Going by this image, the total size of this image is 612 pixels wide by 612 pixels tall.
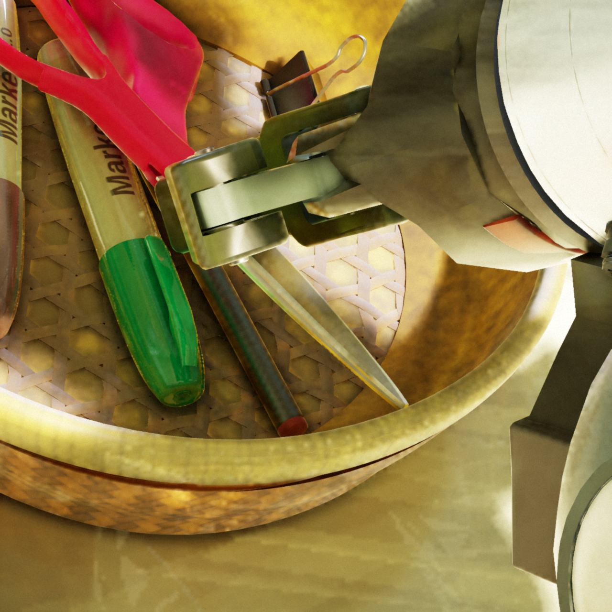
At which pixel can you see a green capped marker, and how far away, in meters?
[131, 240], 0.677 meters

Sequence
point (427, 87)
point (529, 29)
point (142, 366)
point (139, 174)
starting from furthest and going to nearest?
point (139, 174), point (142, 366), point (427, 87), point (529, 29)

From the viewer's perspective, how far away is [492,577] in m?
0.666

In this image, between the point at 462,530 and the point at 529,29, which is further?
the point at 462,530

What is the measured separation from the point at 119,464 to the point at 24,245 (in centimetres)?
12.1

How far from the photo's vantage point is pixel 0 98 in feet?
2.284

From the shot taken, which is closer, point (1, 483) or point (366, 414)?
point (1, 483)

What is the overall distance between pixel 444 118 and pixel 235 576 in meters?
0.166

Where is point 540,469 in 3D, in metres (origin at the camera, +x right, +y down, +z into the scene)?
(0.051, 0.035, 0.509)

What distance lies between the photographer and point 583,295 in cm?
52.4

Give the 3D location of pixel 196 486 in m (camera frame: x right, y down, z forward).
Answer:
(-0.029, 0.047, 0.618)

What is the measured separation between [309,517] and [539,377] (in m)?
0.102

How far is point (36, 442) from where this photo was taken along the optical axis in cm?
58.7

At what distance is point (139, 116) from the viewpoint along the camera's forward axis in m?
0.688

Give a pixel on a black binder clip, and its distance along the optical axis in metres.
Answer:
(304, 92), 0.746 metres

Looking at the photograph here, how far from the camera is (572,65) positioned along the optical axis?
0.486 metres

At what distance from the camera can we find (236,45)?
769 mm

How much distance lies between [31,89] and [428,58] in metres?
0.226

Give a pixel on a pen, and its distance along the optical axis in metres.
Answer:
[257, 354], 0.678 metres

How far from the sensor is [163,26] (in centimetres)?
75.3
